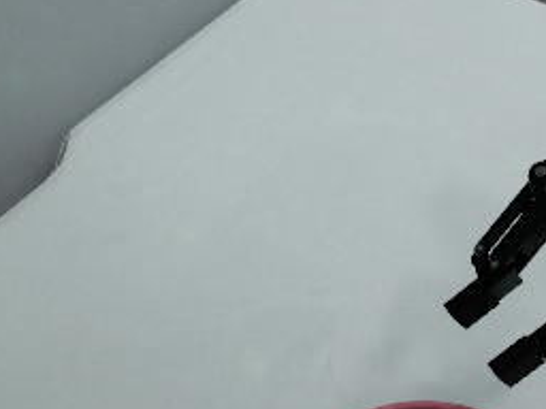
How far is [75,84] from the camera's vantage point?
0.509 m

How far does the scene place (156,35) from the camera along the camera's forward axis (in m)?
0.565

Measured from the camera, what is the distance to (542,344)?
0.807ft

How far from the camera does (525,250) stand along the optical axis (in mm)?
272

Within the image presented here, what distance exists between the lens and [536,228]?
267mm
